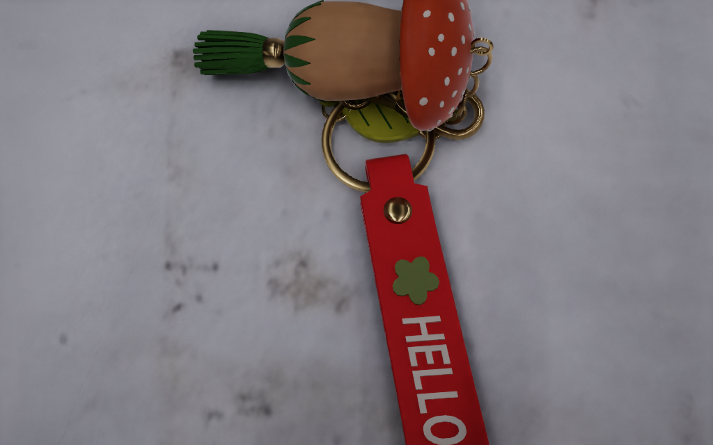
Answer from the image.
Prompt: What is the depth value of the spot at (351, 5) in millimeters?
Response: 156 mm

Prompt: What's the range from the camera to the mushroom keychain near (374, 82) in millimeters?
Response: 156 mm

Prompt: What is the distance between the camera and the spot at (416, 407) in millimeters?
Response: 137 mm

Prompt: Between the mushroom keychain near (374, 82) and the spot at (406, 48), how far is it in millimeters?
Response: 19 mm

